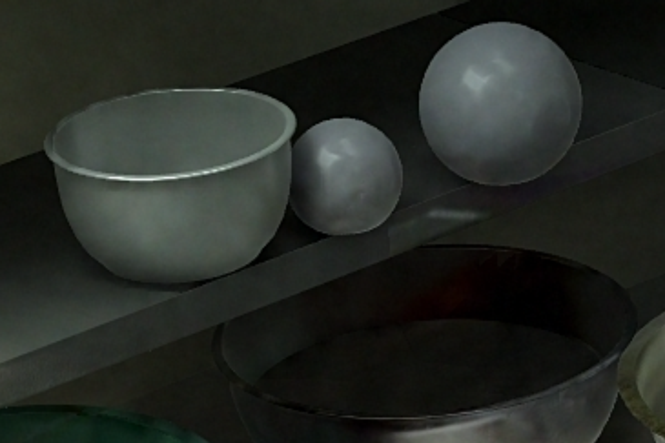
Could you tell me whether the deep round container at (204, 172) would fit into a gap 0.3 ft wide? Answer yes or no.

No.

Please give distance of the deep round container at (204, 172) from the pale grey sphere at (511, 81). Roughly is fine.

Approximately 1 ft.

